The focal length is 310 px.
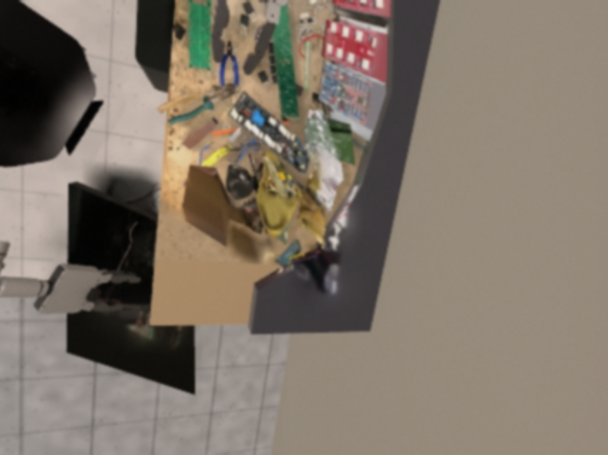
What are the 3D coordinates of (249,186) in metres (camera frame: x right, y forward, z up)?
(-0.150, 0.856, 0.113)

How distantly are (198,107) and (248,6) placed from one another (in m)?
0.28

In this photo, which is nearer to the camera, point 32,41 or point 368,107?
point 368,107

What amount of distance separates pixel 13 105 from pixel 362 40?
1.16 metres

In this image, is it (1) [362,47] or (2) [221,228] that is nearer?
(2) [221,228]

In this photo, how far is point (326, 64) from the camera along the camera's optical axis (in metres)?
0.85

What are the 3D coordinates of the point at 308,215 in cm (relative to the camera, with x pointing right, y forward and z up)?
(1.1, 90.4, 3.7)

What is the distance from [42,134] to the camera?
1099 mm

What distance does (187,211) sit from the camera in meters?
0.79

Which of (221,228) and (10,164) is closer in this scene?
(221,228)

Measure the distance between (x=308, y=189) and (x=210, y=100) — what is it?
0.34m

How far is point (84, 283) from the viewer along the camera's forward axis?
1.00 m

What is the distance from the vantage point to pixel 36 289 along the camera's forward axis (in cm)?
87.3

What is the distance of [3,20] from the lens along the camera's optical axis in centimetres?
100.4

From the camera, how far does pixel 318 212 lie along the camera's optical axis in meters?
0.90

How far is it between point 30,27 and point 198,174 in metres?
0.88

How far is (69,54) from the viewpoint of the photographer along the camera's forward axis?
3.529ft
